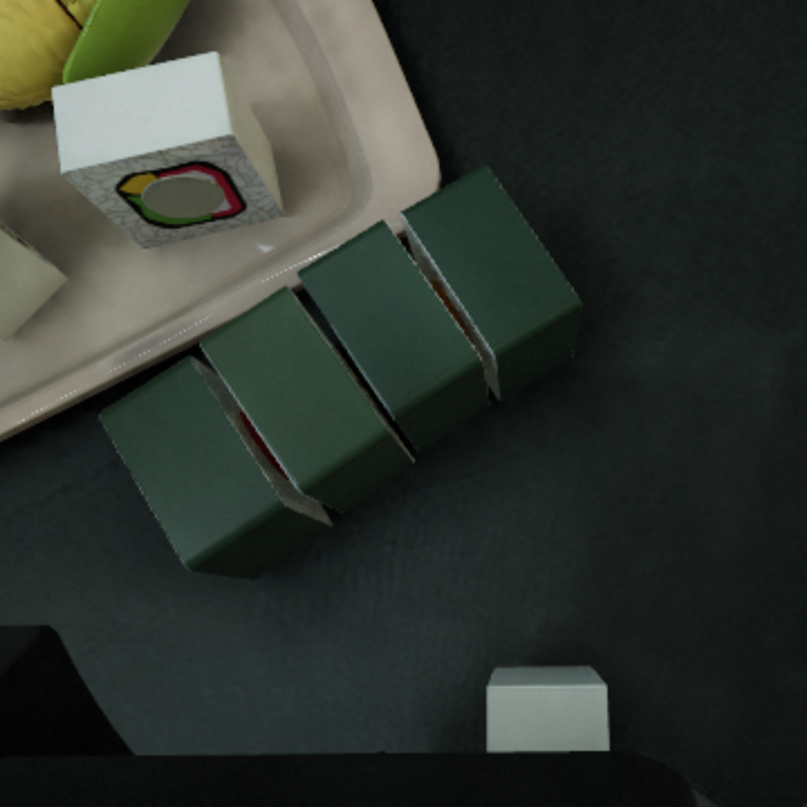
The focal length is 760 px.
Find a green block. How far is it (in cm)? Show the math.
Location: (449, 391)
Opposite edges: (340, 244), (460, 423)
Apparent size = sqrt((460 - 340)^2 + (423 - 244)^2) = 216 px
Physical size ≈ 4.7 cm
Distance from the camera = focal length * physical size / apparent size = 760 * 4.7 / 216 = 16.5 cm
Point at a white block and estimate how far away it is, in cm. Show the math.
Location: (180, 133)
Opposite edges: (63, 175), (261, 131)
Apparent size = sqrt((261 - 63)^2 + (175 - 131)^2) = 203 px
Physical size ≈ 4.6 cm
Distance from the camera = focal length * physical size / apparent size = 760 * 4.6 / 203 = 17.2 cm
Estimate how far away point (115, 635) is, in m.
0.173
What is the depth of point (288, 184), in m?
0.198
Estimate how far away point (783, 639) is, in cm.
17.1
